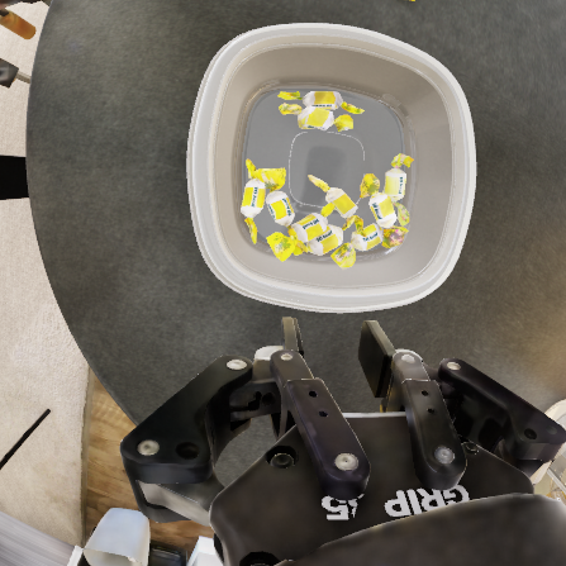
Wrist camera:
From the yellow sweet at <307, 118> to the point at <313, 383> it is 7 in.
The distance between the lens and the point at <144, 165> is 9 in.
The vector from the point at <144, 165> to the point at <533, 399> has a length of 18 in.
The estimated depth of the yellow sweet at <307, 118> from the camera is 9 in.
The camera sees the point at <533, 399> at a depth of 12 in.
